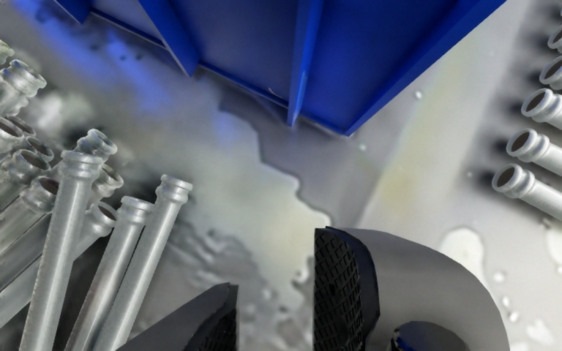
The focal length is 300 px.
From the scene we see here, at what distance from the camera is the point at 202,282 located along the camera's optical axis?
0.462 feet

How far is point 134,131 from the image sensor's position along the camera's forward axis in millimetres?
152

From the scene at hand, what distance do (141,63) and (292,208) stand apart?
0.111 m

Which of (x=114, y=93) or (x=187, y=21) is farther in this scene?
(x=114, y=93)

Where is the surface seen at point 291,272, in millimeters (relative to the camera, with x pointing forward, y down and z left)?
(142, 46, -5)

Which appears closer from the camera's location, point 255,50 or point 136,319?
point 255,50

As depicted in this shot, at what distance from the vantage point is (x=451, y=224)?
14.6cm

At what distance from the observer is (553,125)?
0.149 meters

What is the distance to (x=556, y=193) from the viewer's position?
0.446 feet

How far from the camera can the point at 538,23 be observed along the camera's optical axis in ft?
0.537

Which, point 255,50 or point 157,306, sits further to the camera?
point 157,306

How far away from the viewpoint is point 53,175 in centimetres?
13.5

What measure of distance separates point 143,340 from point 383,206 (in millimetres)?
121

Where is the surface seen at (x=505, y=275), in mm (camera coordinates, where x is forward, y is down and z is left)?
(142, 48, -108)

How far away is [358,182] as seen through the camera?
0.489 feet

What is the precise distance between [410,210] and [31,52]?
215 mm

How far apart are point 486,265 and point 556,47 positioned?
0.120m
